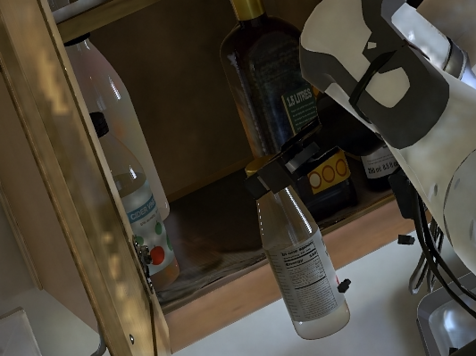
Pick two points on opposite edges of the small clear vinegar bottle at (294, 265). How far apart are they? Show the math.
Physical size: about 5.4 cm
Edges: (273, 273), (327, 253)
Size in pixels = sqrt((327 - 273)^2 + (273 - 253)^2) = 58 px
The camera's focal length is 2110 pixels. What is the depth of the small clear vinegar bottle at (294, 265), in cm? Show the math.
Distance = focal length * physical size / size in pixels = 2110 * 5.4 / 58 = 196.4 cm
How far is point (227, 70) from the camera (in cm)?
213.0
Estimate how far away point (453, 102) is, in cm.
149.0
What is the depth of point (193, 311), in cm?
207.6
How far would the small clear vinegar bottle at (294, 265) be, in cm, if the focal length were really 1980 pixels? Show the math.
Distance = focal length * physical size / size in pixels = 1980 * 5.4 / 58 = 184.3 cm
